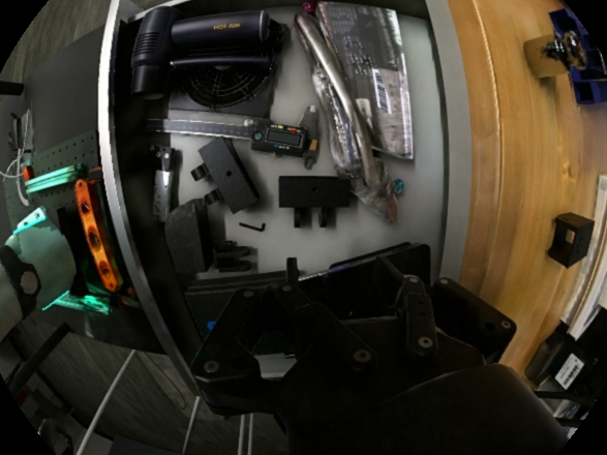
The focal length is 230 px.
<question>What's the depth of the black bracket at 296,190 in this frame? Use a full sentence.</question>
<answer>The black bracket at 296,190 sits 24.1 centimetres from the camera.</answer>
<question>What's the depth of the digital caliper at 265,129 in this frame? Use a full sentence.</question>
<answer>The digital caliper at 265,129 has a depth from the camera of 23.9 centimetres.</answer>
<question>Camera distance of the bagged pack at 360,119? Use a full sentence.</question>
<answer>The depth at the bagged pack at 360,119 is 20.7 centimetres.</answer>
